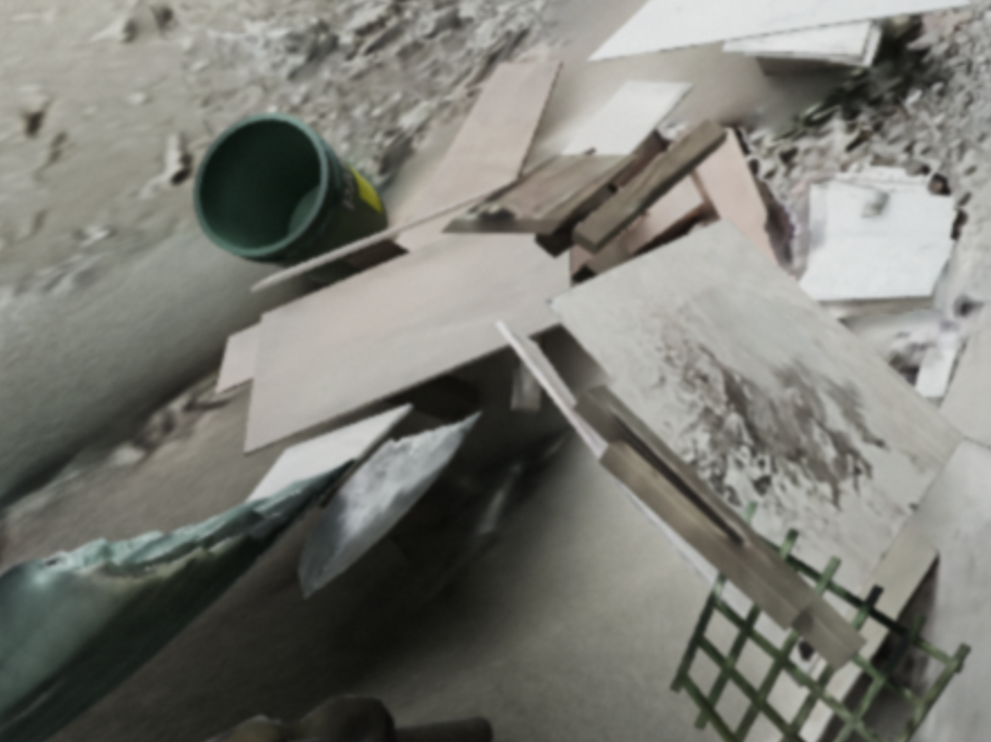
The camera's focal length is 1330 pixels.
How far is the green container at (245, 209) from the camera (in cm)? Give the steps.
Physical span ≈ 27.3 cm
Edge pixels: (197, 221), (344, 162)
Apparent span = √((344 − 197)² + (221 − 162)²) = 158 px
Distance from the camera = focal length × physical span / apparent span = 1330 × 27.3 / 158 = 229.8 cm
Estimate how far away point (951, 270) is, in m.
2.20
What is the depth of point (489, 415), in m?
2.40
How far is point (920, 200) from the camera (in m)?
2.22
